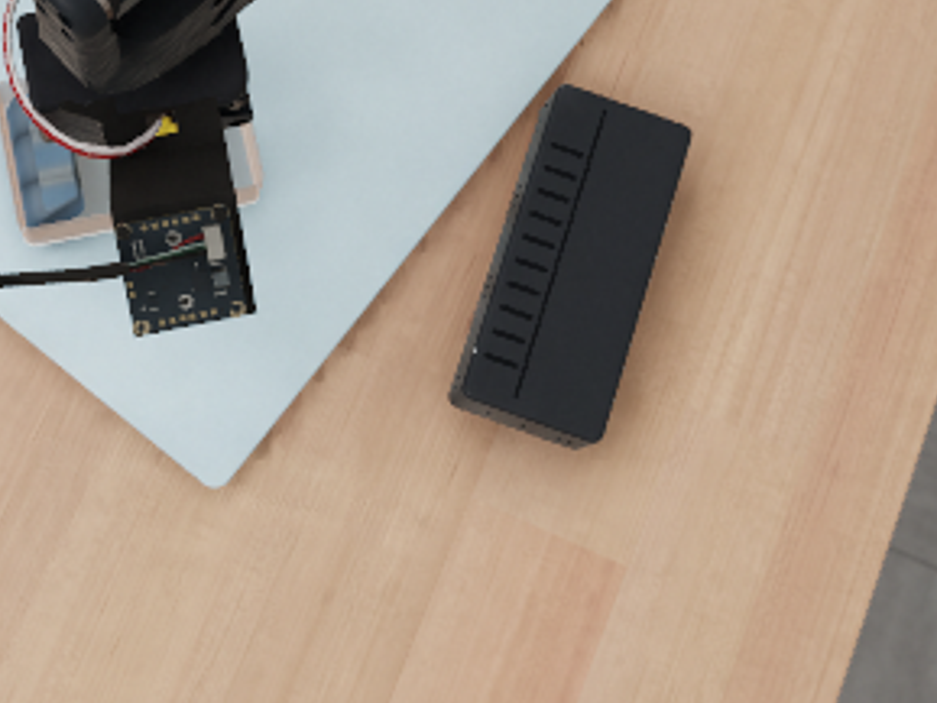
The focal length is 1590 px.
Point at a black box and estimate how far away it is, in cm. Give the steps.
Pixel: (569, 367)
Endpoints: (521, 430), (625, 104)
Size in pixels = √((625 − 521)² + (430 − 104)²) = 342 px
Real size ≈ 12.4 cm
Depth = focal length × real size ÷ size in pixels = 1590 × 12.4 ÷ 342 = 57.6 cm
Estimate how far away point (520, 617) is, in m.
0.558
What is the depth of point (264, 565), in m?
0.558
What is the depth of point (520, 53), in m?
0.604
